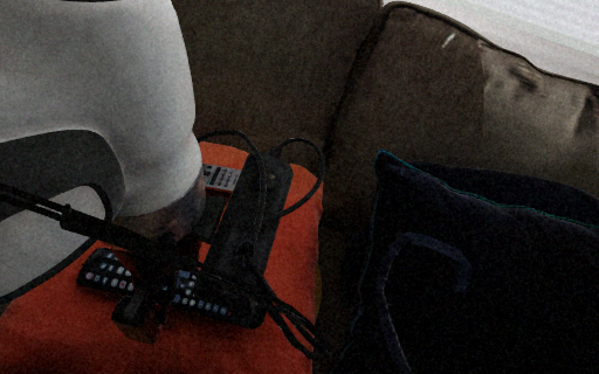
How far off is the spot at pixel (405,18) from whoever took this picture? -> Approximately 27.6 in.
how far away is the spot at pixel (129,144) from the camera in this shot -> Approximately 7.4 in.
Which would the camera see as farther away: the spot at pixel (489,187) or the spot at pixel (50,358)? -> The spot at pixel (489,187).
